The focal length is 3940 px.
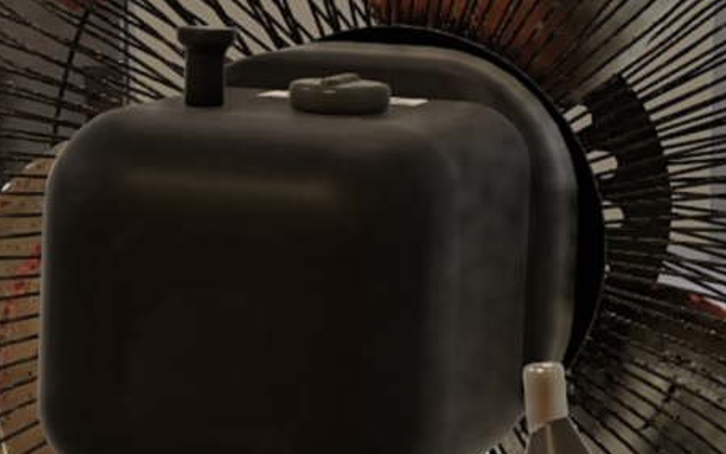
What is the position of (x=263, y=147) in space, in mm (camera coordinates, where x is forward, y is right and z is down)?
(927, -23, -19)

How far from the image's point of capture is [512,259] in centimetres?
100.2

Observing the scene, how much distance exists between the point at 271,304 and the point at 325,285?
0.55 inches

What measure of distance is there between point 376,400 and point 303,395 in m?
0.017

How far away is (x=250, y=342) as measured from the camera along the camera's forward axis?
3.030 feet

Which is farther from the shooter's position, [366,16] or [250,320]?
[366,16]

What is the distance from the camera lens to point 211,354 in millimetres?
926

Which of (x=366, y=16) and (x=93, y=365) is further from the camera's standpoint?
(x=366, y=16)

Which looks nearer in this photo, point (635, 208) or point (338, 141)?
point (338, 141)

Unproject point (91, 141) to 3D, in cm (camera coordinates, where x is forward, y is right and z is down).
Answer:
(93.9, -6.5, -2.0)

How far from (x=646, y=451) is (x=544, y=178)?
0.403 feet

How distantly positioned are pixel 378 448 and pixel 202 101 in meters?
0.103

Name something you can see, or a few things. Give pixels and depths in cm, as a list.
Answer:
- black fan [157, 256]: 92.8 cm

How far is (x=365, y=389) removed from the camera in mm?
920

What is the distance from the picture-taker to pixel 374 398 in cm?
92.0

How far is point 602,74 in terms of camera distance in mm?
1109

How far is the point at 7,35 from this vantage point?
108.4cm

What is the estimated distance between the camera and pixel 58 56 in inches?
65.16
